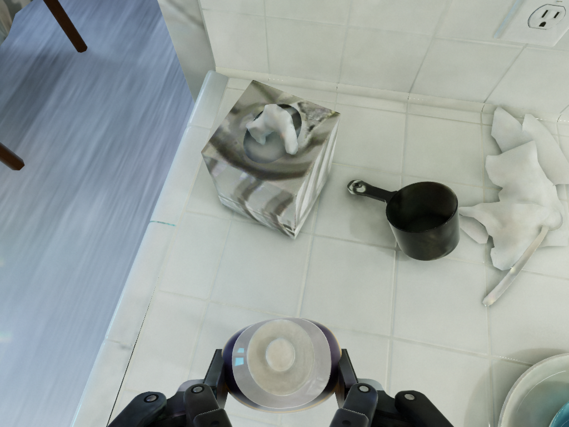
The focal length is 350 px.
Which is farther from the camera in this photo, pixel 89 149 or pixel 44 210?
pixel 89 149

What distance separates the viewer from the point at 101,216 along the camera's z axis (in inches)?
58.41

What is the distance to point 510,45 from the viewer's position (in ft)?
1.457

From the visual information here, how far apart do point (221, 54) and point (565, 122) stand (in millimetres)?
535

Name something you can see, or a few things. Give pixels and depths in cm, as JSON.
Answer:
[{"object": "thin greyish-white strip", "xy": [493, 298], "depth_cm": 42.0}, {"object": "black measuring pot", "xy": [419, 213], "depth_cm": 46.0}, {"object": "crumpled white sheet", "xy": [521, 149], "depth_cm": 47.3}]

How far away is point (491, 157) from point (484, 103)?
11.0 centimetres

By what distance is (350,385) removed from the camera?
0.533 feet

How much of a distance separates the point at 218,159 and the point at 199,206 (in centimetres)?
13.8

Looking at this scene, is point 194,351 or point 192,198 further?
point 192,198

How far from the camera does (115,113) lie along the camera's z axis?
5.595 feet

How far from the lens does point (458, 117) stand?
1.770 ft

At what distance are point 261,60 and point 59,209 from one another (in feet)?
4.431

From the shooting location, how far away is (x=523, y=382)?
14.50 inches

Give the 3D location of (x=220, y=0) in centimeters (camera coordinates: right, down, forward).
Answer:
(-8.5, -28.3, 46.6)

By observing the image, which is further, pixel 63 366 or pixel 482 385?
pixel 63 366

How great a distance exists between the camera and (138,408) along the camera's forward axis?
0.141 m

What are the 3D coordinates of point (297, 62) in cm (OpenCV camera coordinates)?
(1.9, -23.0, 53.5)

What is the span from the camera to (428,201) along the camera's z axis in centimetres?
44.4
